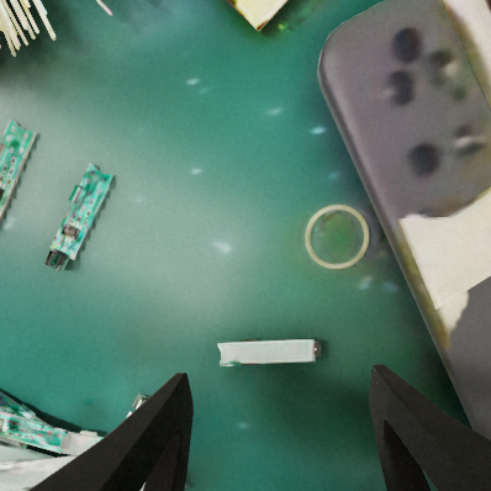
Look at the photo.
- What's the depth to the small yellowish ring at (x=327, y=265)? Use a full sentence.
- The estimated depth of the small yellowish ring at (x=327, y=265) from the camera is 13.5 cm.
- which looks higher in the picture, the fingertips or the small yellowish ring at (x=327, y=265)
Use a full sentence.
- In the picture, the small yellowish ring at (x=327, y=265) appears higher than the fingertips.
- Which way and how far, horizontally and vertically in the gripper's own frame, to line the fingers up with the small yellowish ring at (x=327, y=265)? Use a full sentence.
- Move the gripper 1.7 cm to the right and 1.9 cm up.
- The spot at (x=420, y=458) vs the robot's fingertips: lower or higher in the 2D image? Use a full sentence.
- In the 2D image, the spot at (x=420, y=458) appears lower than the robot's fingertips.
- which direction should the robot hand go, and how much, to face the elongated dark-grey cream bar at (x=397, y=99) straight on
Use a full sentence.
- You point straight at the elongated dark-grey cream bar at (x=397, y=99) after moving 3.7 cm to the right and 7.0 cm up.
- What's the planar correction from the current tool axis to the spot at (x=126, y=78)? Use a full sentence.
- To point right at the spot at (x=126, y=78), I need to shift 4.7 cm to the left and 7.5 cm up.
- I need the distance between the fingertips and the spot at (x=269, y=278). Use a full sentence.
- The gap from the gripper tips to the spot at (x=269, y=278) is around 4.1 cm.
